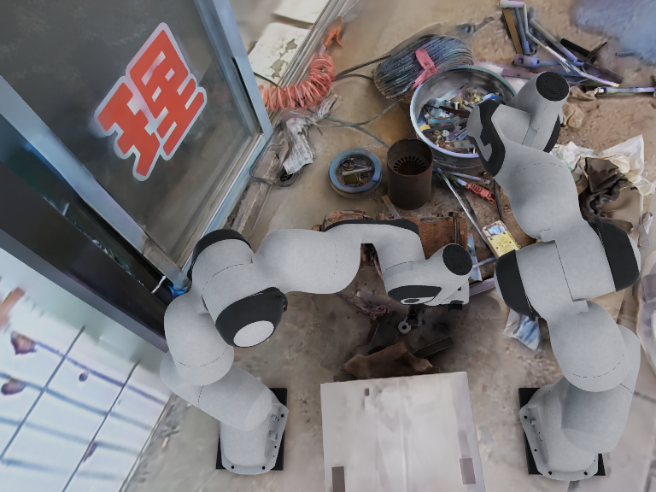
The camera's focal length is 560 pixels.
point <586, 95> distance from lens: 1.75 m
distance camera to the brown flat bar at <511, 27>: 1.94 m
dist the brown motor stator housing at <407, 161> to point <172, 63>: 0.70 m
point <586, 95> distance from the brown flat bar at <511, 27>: 0.38 m
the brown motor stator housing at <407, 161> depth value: 1.62 m
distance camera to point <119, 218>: 1.34 m
